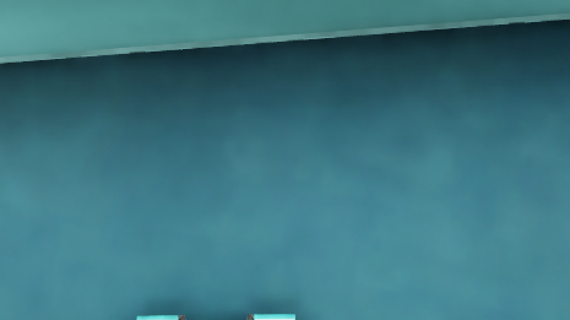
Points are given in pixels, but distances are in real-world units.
d(pixel 357,59, pixel 54,260)	7.5 centimetres
distance from pixel 399,242 to pixel 329,141	2.5 centimetres
depth at pixel 130,201	18.4 centimetres
viewer distance to pixel 54,260	18.2 centimetres
estimated depth of pixel 357,59	18.9 centimetres
